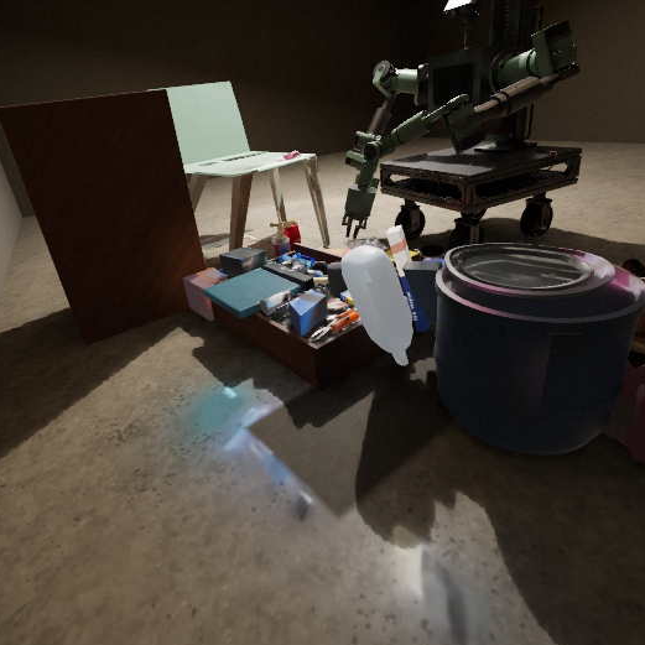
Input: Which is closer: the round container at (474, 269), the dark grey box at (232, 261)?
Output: the round container
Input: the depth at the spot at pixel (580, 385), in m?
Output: about 0.781 m
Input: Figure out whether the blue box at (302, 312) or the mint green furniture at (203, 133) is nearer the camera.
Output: the blue box
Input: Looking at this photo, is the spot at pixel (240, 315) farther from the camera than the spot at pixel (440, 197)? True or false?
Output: false
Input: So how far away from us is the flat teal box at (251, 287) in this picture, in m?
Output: about 1.330 m
